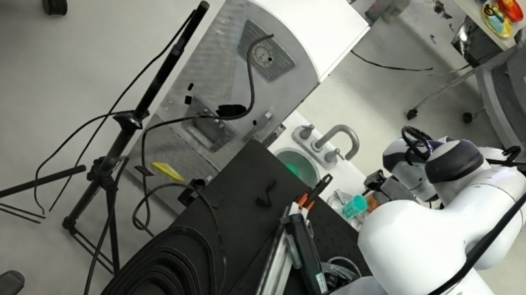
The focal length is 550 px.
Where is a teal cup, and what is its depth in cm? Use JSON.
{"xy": [361, 204], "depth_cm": 156.3}
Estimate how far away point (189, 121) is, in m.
1.423
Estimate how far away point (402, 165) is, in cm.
133.4
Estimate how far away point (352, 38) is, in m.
1.328
